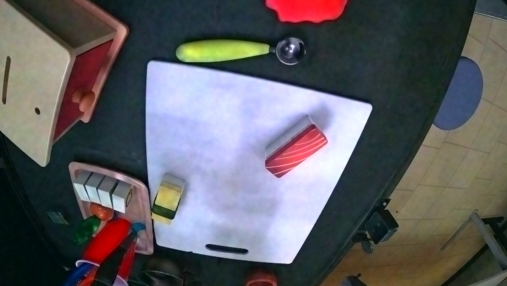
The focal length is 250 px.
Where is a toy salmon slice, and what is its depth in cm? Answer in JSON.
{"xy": [289, 155], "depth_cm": 27.9}
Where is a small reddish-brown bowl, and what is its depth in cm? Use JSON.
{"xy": [268, 280], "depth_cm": 44.8}
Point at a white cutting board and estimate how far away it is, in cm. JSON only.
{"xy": [248, 203], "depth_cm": 36.7}
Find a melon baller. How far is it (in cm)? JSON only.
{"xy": [296, 48], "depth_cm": 25.5}
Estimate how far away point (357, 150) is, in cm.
32.7
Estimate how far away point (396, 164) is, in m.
0.34
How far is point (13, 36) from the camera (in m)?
0.13
